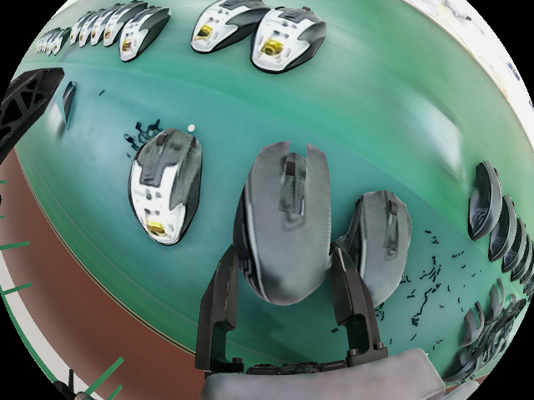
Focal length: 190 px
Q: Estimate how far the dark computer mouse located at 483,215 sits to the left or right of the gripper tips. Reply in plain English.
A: From here, 0.274 m to the right.
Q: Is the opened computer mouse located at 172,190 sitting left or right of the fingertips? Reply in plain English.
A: I'd say left.
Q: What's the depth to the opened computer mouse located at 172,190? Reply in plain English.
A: Maybe 0.153 m.
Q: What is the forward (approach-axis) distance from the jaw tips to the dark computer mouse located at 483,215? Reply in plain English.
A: Approximately 0.018 m.
